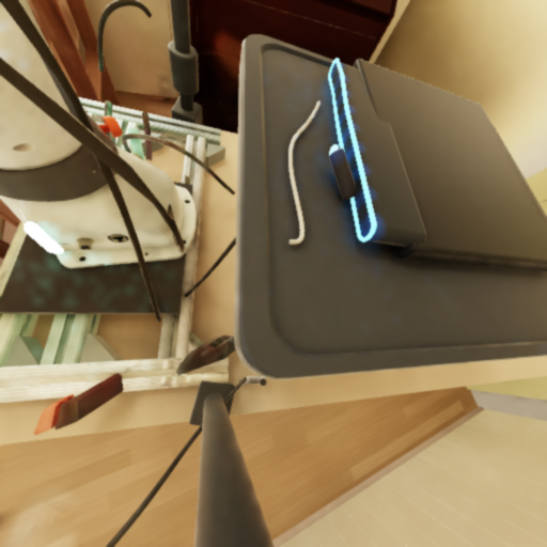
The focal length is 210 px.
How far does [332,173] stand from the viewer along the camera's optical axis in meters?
0.22

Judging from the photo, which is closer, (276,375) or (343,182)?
(276,375)

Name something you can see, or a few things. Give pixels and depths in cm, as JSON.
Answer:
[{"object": "flat black box", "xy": [400, 127], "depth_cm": 23.9}]

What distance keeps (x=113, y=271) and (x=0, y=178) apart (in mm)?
143

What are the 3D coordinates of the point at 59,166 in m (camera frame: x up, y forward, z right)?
(0.101, 0.202, -0.202)

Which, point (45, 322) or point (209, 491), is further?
point (45, 322)

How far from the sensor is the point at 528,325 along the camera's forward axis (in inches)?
8.63

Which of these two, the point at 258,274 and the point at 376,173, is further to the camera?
the point at 376,173

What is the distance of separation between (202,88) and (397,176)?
52.08 inches

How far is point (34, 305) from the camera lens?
0.880ft

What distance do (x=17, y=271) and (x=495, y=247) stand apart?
548mm

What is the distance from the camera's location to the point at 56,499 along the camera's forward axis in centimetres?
76.8

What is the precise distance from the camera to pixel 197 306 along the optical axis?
0.37 m

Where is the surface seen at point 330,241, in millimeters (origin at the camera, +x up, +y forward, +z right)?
(28, 187, 50)

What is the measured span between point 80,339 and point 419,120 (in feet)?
1.66

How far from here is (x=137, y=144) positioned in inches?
12.94

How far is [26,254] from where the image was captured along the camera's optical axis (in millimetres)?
283

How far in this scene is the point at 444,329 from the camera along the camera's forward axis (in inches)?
7.38
